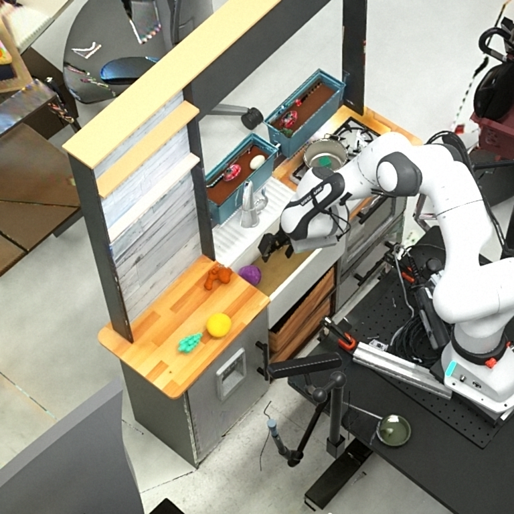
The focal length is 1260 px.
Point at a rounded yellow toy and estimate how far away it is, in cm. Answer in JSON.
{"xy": [214, 322], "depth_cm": 335.4}
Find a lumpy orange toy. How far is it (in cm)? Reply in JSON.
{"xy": [215, 274], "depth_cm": 345.2}
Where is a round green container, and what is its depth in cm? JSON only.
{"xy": [397, 427], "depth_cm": 308.2}
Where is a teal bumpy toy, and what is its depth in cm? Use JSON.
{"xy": [193, 341], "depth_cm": 334.4}
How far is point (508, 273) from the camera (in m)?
2.781
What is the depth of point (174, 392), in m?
3.300
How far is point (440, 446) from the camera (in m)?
3.056
